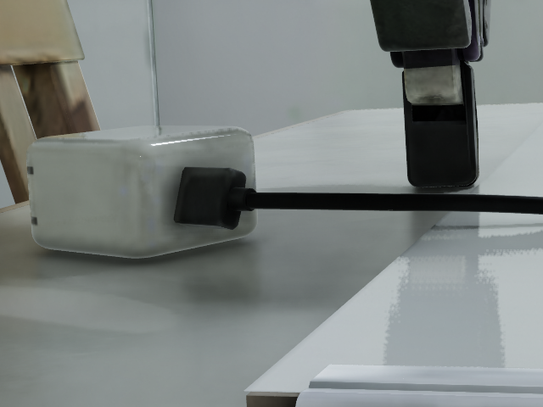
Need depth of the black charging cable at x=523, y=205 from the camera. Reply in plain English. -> Looks like 11.3in.
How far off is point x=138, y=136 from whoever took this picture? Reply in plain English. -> Around 12.7in.
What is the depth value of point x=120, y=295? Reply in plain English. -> Approximately 10.8in.
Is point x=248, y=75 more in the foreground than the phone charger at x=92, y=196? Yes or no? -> no
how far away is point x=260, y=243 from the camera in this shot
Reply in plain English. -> Estimated at 13.1in.
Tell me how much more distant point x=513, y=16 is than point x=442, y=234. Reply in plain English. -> About 69.7in further away.
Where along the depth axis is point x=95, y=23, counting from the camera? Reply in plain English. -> 87.9in or so.
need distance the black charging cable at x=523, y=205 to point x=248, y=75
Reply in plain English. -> I'd say 75.0in.
